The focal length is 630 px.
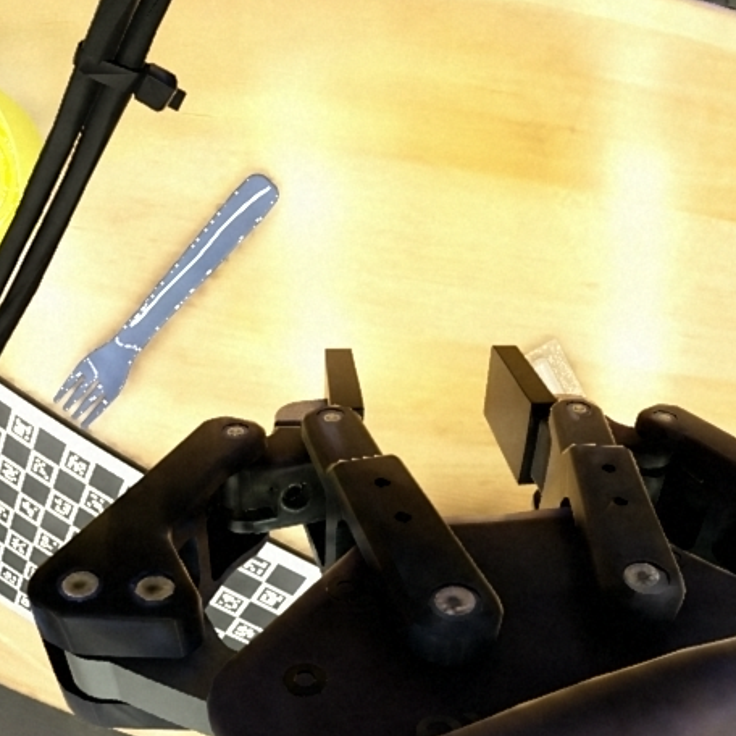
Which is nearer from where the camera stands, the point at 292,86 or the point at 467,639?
the point at 467,639

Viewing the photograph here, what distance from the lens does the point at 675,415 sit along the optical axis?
0.126 metres

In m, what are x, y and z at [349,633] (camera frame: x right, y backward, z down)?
(-0.002, -0.076, 0.034)

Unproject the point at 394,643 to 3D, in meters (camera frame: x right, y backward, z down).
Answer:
(0.004, -0.074, 0.034)

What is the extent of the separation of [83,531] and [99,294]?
246 millimetres

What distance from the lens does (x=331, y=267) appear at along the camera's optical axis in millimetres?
288

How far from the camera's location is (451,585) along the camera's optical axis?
7.6 cm

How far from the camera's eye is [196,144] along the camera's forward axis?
0.881 ft

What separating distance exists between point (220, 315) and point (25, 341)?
12.2 centimetres

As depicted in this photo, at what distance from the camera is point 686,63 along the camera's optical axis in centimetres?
23.6

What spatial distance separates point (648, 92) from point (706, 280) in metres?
0.094

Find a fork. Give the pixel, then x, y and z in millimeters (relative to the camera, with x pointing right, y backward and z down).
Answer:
[179, 283], at (-90, -290, -40)

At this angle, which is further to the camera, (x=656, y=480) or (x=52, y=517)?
(x=52, y=517)

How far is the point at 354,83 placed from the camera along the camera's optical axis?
25.3 cm

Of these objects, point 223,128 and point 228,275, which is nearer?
point 223,128

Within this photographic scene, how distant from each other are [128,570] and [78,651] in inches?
0.54

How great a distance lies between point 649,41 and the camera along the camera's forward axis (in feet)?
0.768

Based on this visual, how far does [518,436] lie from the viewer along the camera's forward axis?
147 mm
